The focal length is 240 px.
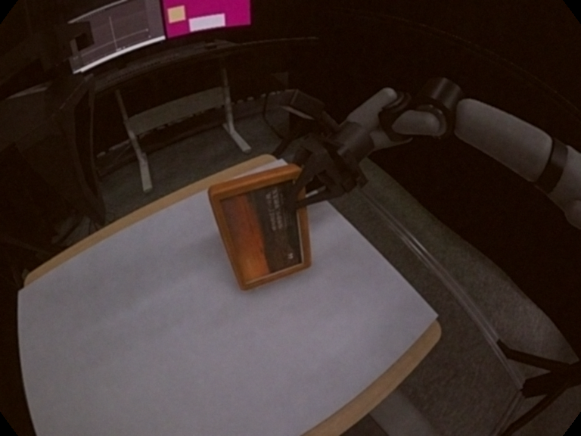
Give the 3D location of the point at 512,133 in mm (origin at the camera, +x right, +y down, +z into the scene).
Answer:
(234, -89, 165)

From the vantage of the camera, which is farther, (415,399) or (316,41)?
(316,41)

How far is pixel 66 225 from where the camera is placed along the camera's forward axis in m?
1.179

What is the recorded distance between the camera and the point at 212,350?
308 mm

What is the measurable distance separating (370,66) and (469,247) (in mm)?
1201

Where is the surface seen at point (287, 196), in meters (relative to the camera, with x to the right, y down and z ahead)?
(-0.004, -0.027, 0.305)

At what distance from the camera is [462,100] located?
0.212 meters

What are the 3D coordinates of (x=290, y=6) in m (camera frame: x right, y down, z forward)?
(-0.002, -1.005, 0.832)

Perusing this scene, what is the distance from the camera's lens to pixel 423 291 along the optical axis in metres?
0.992

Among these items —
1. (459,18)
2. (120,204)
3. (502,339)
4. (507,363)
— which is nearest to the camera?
(459,18)

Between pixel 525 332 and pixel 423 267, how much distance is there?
32.06 inches

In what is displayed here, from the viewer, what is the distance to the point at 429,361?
778mm

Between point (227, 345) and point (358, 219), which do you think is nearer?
point (227, 345)

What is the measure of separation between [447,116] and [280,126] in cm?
181.1

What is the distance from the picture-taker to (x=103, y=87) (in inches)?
25.24

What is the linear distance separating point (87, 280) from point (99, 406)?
0.251m

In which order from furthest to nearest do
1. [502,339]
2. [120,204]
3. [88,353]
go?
[120,204]
[502,339]
[88,353]

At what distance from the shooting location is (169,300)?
1.159ft

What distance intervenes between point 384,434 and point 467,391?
1.788 feet

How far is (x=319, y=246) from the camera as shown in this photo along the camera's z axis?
0.434 meters

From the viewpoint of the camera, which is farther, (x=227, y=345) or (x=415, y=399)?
(x=415, y=399)

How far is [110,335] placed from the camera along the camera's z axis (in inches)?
11.67

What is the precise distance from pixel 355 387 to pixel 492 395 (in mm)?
1083
